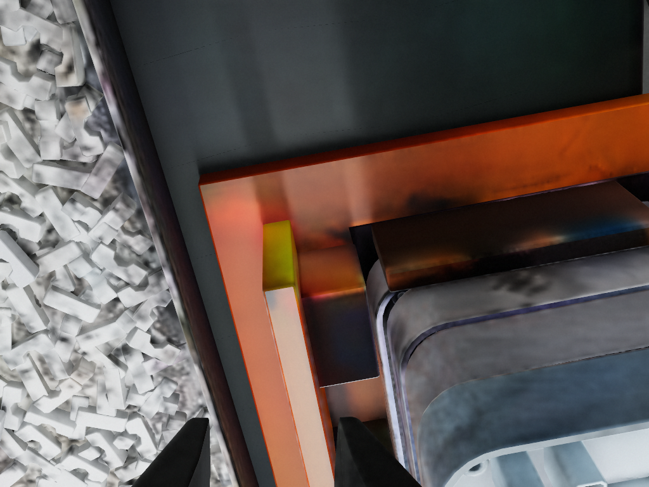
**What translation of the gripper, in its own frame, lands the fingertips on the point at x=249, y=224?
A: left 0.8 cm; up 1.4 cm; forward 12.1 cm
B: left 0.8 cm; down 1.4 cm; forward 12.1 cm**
B: left 0.8 cm; down 1.4 cm; forward 12.1 cm

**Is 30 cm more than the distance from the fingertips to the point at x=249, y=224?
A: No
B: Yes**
B: Yes

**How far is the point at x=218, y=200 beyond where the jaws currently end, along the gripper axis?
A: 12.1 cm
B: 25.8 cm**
A: 12.1 cm

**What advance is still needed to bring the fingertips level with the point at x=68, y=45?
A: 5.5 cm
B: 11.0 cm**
B: 11.0 cm

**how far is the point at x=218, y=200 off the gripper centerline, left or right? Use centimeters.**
Left 1.7 cm.

